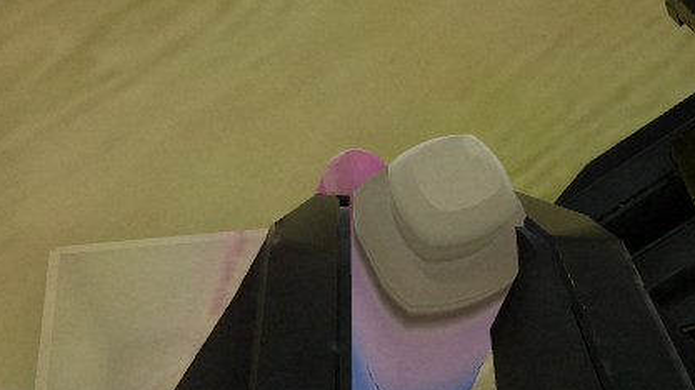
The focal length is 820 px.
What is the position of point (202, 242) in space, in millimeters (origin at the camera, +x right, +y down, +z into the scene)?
(-31, 10, 172)

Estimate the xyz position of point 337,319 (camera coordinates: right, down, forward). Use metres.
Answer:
(-0.001, 0.011, 0.071)

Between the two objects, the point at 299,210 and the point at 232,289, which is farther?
the point at 232,289

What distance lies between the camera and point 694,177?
0.172 meters

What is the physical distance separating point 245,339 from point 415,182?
0.022m

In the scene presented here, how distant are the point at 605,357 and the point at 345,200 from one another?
4.8 centimetres

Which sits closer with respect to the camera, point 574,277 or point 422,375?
point 574,277

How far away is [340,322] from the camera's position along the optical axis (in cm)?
7.2

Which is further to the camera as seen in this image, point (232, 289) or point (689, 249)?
point (232, 289)

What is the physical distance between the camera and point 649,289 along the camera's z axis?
0.149 m

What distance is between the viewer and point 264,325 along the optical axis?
0.070 metres

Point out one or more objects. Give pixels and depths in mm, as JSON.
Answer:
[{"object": "pink blue lipstick", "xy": [444, 189], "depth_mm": 80}]

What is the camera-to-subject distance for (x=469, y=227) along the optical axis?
80 mm

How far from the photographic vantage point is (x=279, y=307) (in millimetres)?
72

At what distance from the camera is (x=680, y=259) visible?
149 mm

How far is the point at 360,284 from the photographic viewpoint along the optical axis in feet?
0.331
